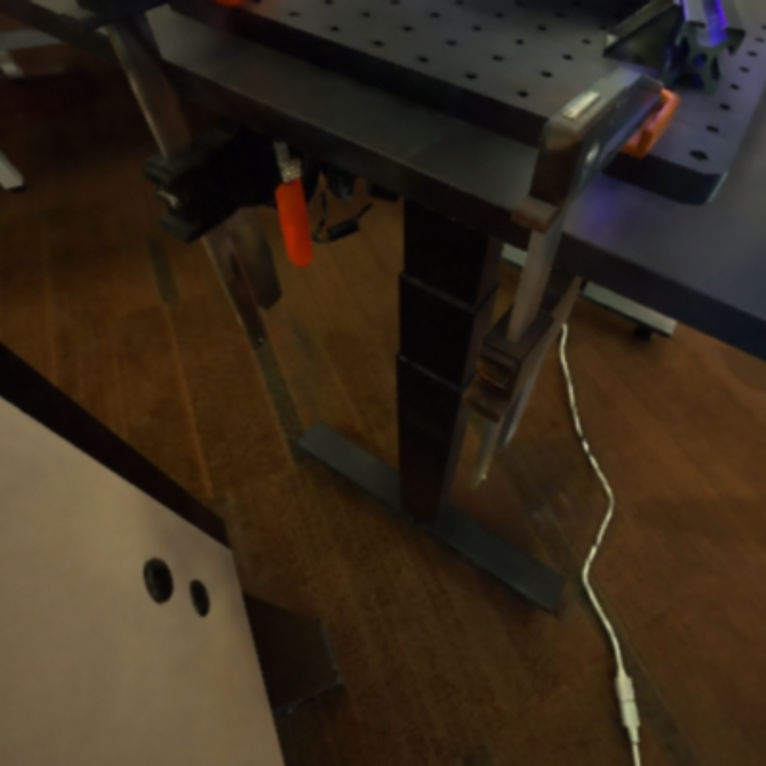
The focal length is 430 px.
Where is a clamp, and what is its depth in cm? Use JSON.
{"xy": [630, 100], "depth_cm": 14.5}
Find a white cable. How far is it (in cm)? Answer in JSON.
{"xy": [625, 698], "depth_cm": 75.2}
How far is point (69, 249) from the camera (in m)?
1.252
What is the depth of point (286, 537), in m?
0.872
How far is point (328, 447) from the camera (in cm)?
92.2
